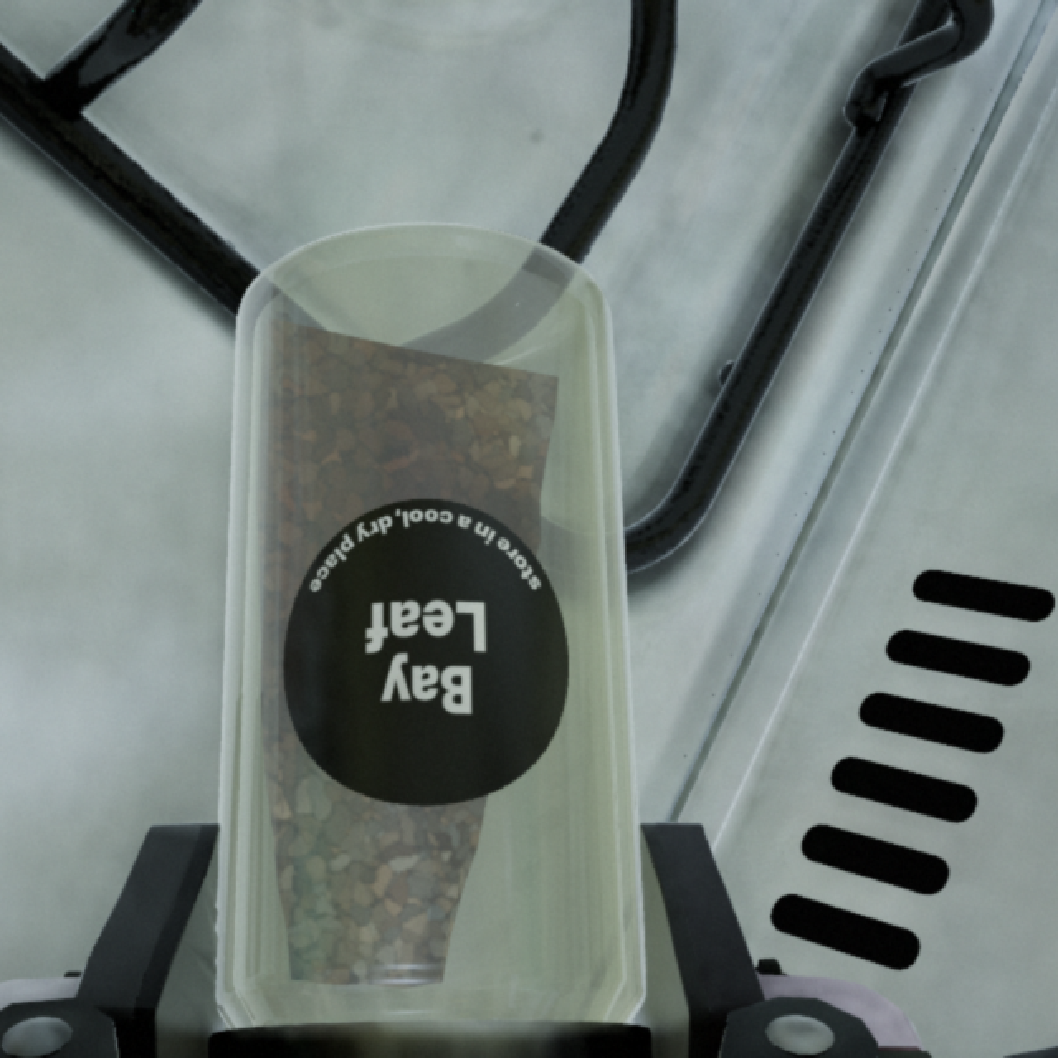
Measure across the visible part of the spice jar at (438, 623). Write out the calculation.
Actual span ~ 4.0 cm
Opposite edges: (224, 627), (627, 620)
Apparent span = sqrt((627 - 224)**2 + (627 - 620)**2) = 403 px
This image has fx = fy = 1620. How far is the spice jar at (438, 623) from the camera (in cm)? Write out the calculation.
Depth = focal length * actual span / apparent span = 1620 * 4.0 / 403 = 16.1 cm
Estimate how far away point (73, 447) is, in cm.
19.8
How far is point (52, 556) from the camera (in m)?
0.196
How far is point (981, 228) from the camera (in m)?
0.286
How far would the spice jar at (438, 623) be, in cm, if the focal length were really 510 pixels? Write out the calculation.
Depth = focal length * actual span / apparent span = 510 * 4.0 / 403 = 5.1 cm
